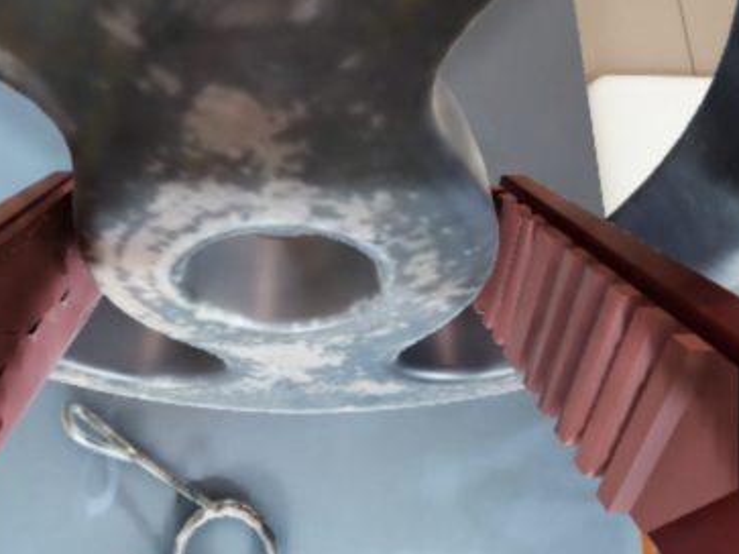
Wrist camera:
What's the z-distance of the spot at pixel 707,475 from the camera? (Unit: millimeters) 44 mm.
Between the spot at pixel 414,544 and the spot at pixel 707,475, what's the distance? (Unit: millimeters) 190 mm.
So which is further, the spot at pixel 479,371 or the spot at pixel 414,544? The spot at pixel 414,544.
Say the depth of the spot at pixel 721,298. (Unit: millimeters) 48 mm.
